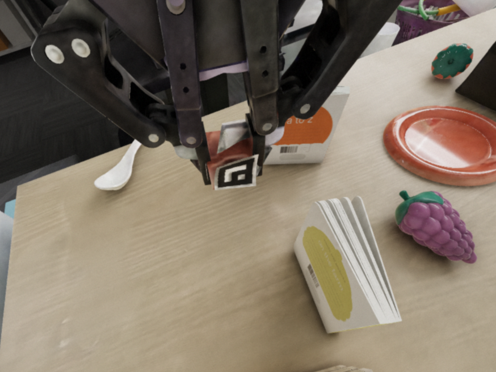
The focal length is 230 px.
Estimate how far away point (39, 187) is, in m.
0.362
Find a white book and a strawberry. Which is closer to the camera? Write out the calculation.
White book: at (361, 299), depth ~ 14.0 cm
Strawberry: at (446, 65), depth ~ 34.8 cm
Comparison: 14.0 < 34.8
Closer to the camera: white book
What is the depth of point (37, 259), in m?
0.295
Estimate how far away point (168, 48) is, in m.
0.079
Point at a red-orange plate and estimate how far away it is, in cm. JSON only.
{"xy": [461, 152], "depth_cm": 29.0}
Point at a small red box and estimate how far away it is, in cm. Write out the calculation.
Position in the image: (241, 167)
Edges: (224, 122), (239, 187)
Apparent span = sqrt((239 - 224)**2 + (187 - 122)**2) = 67 px
True span ~ 4.1 cm
Distance = focal length * true span / apparent span = 230 * 4.1 / 67 = 14.1 cm
